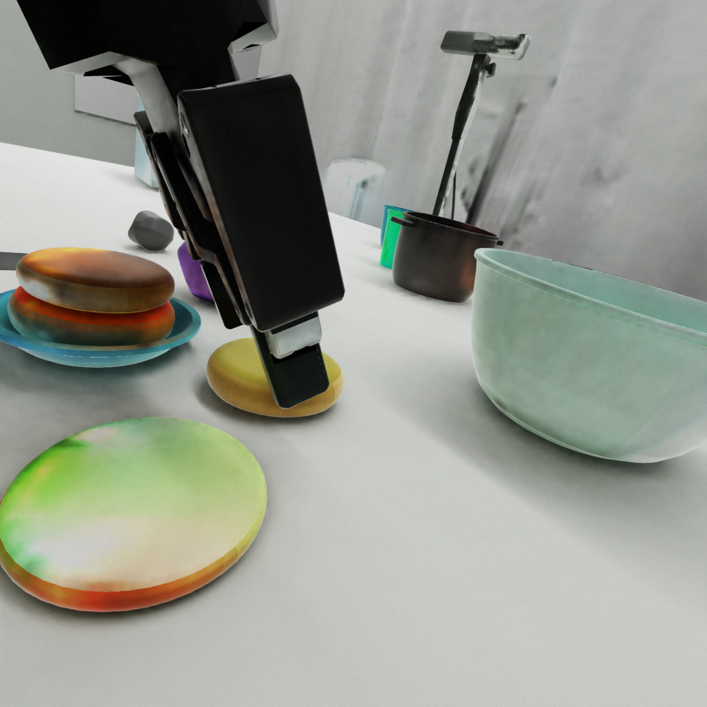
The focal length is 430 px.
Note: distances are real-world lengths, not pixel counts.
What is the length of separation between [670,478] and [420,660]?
185 millimetres

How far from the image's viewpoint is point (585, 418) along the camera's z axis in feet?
0.65

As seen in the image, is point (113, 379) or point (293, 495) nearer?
point (293, 495)

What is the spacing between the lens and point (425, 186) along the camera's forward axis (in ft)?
4.03

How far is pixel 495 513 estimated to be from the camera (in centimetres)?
16.3

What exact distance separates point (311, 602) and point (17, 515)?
76 mm

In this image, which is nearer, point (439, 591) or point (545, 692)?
point (545, 692)

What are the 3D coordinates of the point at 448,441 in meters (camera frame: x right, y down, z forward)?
(0.045, 0.042, 0.206)

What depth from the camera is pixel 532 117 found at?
3.348ft

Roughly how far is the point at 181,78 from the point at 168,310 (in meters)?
0.13

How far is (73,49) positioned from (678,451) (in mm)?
275

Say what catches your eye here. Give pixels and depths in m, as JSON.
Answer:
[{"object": "grey toy", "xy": [151, 236], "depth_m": 0.404}, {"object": "orange-brown disc", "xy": [77, 285], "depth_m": 0.180}, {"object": "flattened round disc", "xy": [98, 526], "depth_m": 0.108}, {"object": "green bowl", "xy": [639, 389], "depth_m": 0.180}, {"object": "black toy cooking pot", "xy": [429, 245], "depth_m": 0.471}]

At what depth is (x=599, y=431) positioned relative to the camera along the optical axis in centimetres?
19.8

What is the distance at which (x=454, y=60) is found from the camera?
1.13 metres

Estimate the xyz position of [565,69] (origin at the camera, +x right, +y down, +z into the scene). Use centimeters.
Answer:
(47.2, -63.2, 96.5)

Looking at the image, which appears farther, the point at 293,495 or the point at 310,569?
the point at 293,495

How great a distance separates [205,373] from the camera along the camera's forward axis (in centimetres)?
21.5

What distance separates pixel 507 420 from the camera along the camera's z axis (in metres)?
0.24
